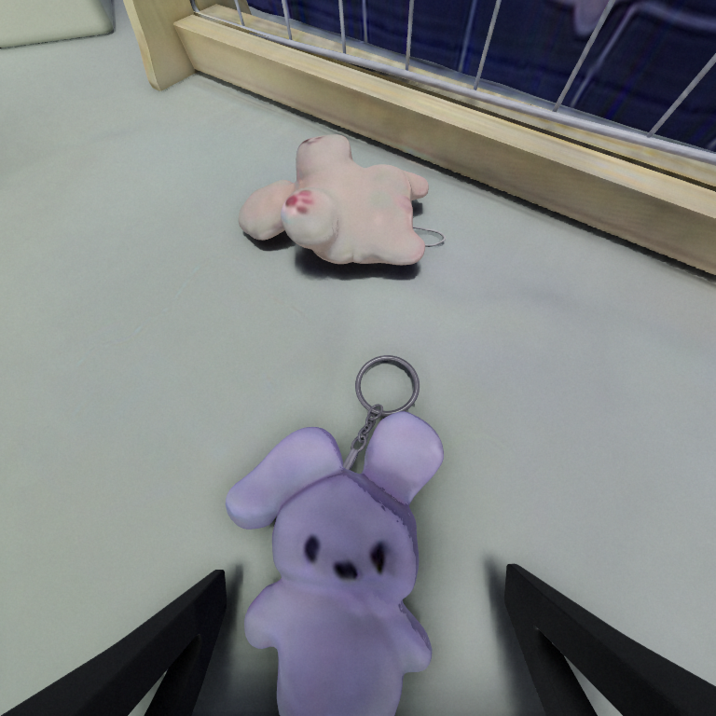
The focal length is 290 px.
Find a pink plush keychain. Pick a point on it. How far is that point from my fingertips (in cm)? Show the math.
Where the fingertips would meet: at (364, 584), depth ≈ 9.2 cm
Pink plush keychain: at (364, 199), depth ≈ 14.8 cm
Forward = object depth - fingertip depth = 14.8 - 9.2 = 5.6 cm
Right of the fingertips ≈ 0.1 cm
Down from the fingertips ≈ -15.3 cm
Total distance = √(forward² + right² + down²) = √(5.6² + 0.1² + (-15.3)²) = 16.3 cm
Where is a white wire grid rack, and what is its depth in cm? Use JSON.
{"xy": [420, 120], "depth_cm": 18.6}
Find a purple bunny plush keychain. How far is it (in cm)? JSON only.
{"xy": [331, 560], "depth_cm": 8.5}
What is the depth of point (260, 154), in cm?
21.4
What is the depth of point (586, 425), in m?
0.13
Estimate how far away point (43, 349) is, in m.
0.14
